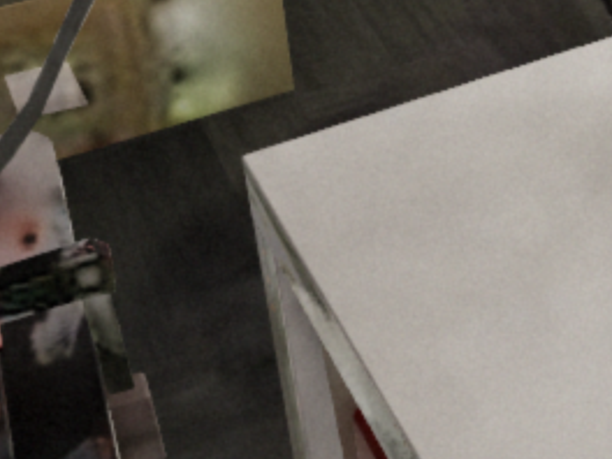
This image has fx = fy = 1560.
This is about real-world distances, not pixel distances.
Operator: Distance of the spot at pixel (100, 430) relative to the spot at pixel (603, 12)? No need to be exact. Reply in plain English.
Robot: distance from the spot at pixel (603, 12) to the spot at pixel (100, 430) is roughly 228 cm
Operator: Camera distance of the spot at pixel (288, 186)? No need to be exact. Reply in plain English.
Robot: The camera sees the spot at pixel (288, 186) at a depth of 101 cm.
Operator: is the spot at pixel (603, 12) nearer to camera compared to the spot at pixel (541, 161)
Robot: no
